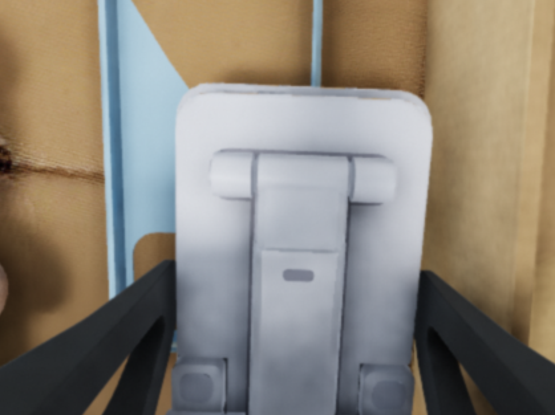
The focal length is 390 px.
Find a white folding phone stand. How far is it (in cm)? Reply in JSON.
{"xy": [310, 196], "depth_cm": 9.3}
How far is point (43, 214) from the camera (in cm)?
14.6
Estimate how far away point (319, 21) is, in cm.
12.8
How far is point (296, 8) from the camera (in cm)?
13.5
